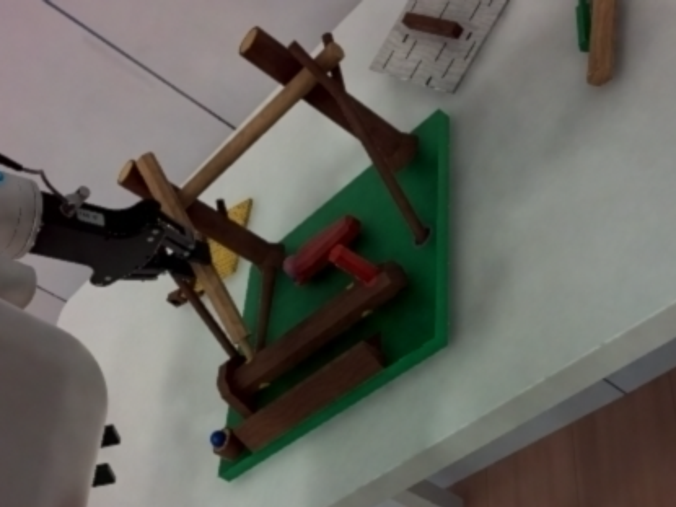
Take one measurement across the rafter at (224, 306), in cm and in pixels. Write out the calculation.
True size ≈ 8.4 cm
Edges: (201, 264), (252, 356)
Size in the image = √((252 − 201)² + (356 − 264)²) = 105 px
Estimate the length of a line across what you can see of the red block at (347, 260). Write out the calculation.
True size ≈ 3.5 cm
Edges: (332, 251), (374, 277)
Size in the image = √((374 − 332)² + (277 − 251)²) = 49 px
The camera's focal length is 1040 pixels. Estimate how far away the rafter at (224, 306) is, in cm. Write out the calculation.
Distance from the camera = focal length × true size / size in the image = 1040 × 8.4 / 105 = 83.2 cm
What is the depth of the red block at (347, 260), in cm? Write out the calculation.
Distance from the camera = focal length × true size / size in the image = 1040 × 3.5 / 49 = 74.3 cm
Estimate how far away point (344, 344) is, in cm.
76.4
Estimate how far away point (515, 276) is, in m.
0.661
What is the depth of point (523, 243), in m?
0.670
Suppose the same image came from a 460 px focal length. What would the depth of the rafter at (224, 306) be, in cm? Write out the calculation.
Distance from the camera = focal length × true size / size in the image = 460 × 8.4 / 105 = 36.8 cm
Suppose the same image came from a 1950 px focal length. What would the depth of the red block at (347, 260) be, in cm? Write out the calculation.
Distance from the camera = focal length × true size / size in the image = 1950 × 3.5 / 49 = 139.3 cm
